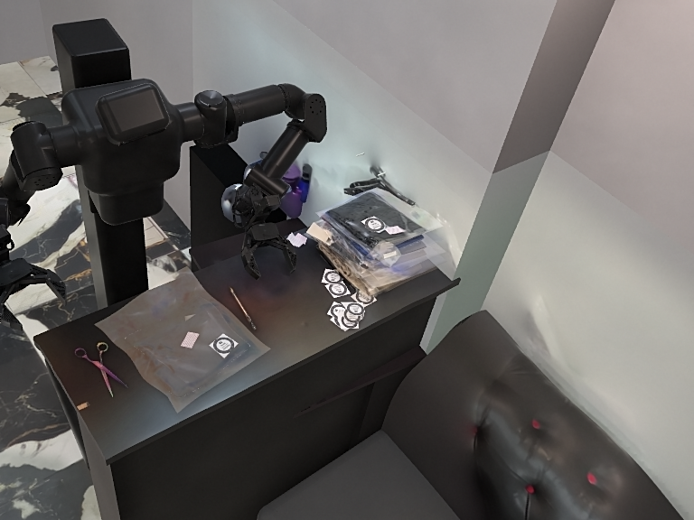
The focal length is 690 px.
[request] Distance of point x=327, y=423 from the lens?
[reply] Its depth is about 7.3 feet.
[request] Can you tell how much farther the camera is from the bagged garment near x=375, y=214 than from the translucent plastic bag near x=172, y=336?
[reply] My estimate is 0.9 feet.
[request] Distance of point x=225, y=97 from the lens?
[reply] Somewhere near 6.1 feet.
